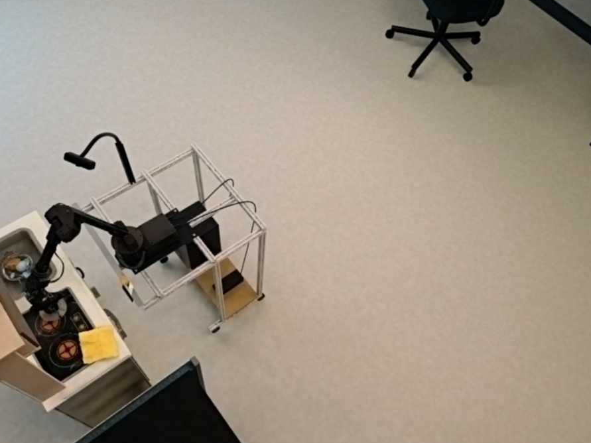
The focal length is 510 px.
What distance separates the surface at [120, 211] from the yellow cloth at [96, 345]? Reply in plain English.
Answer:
I get 3.8 ft.
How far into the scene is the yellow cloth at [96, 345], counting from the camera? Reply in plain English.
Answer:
5.3 ft from the camera.
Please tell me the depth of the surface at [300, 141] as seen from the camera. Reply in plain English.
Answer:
The surface at [300, 141] sits about 9.7 ft away.
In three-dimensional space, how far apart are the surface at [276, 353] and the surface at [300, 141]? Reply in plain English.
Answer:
They're about 4.0 ft apart.
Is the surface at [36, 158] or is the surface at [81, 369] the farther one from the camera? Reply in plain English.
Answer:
Probably the surface at [36, 158].
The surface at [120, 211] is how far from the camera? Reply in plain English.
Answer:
It's roughly 8.7 ft from the lens.
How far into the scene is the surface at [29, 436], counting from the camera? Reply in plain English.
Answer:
Around 6.9 ft.
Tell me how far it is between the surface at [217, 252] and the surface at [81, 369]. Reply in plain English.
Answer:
I get 3.2 ft.
